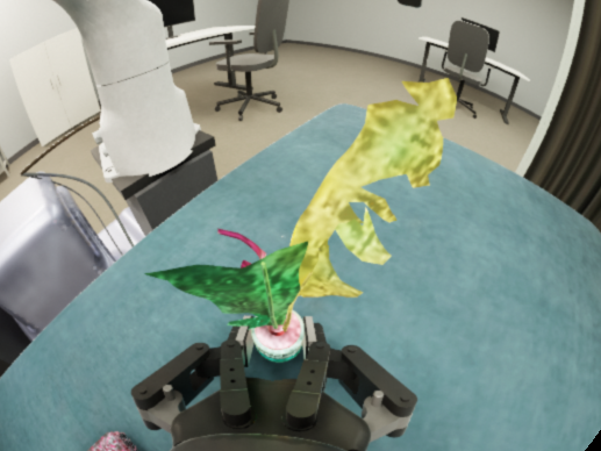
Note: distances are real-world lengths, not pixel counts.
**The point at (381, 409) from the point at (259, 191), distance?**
27.2 cm

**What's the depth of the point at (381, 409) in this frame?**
9.7 cm

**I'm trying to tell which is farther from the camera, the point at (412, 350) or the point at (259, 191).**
the point at (259, 191)

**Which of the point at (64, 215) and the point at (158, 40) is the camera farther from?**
the point at (64, 215)

